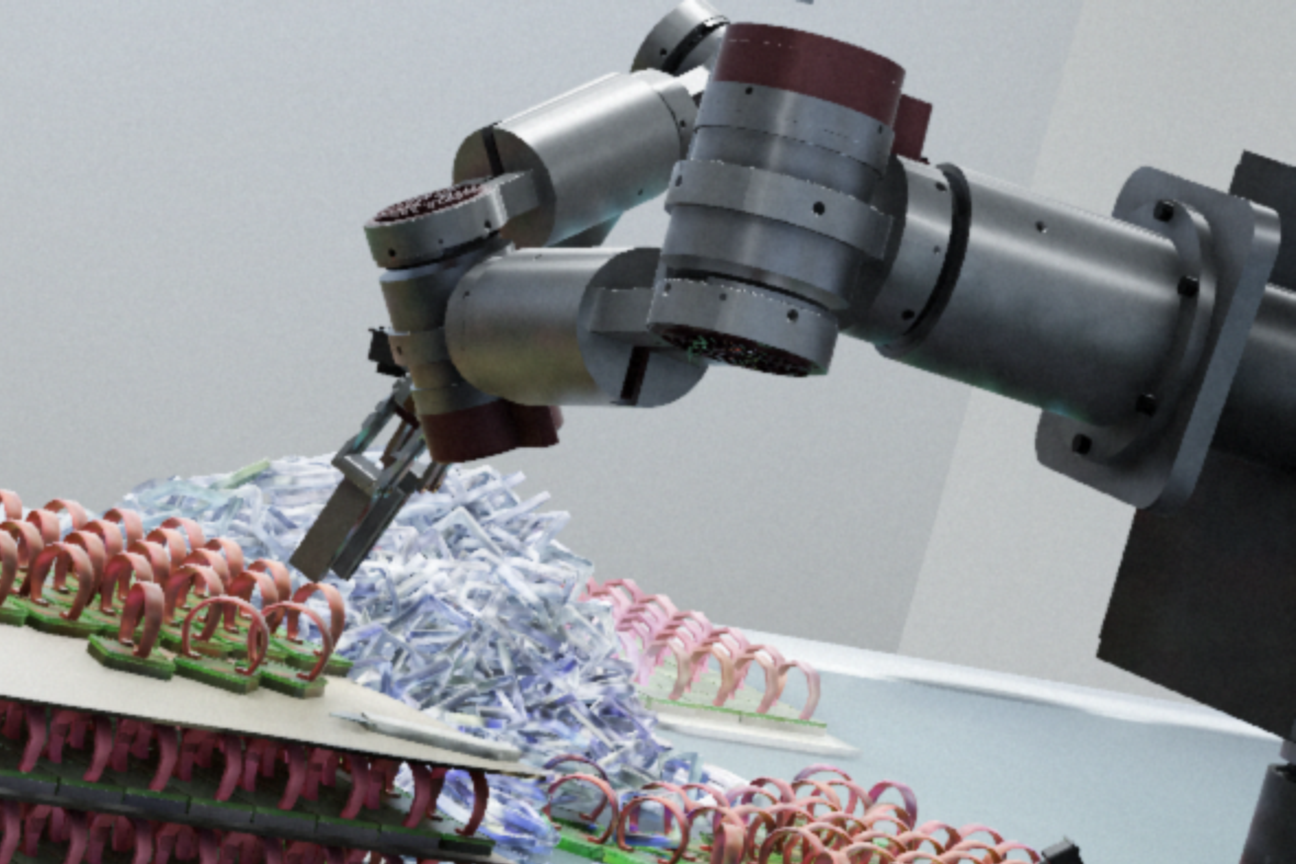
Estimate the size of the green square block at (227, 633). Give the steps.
Physical size ≈ 5.3 cm
Endpoints: (211, 686), (239, 597)
Size in the image = √((239 - 211)² + (686 - 597)²) = 93 px
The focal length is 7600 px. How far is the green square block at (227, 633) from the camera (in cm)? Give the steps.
Depth = focal length · physical size / size in the image = 7600 · 5.3 / 93 = 433.1 cm
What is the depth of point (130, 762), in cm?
419.5
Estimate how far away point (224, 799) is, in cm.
415.3
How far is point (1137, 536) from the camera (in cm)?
395.4
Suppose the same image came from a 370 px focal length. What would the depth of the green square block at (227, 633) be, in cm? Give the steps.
Depth = focal length · physical size / size in the image = 370 · 5.3 / 93 = 21.1 cm
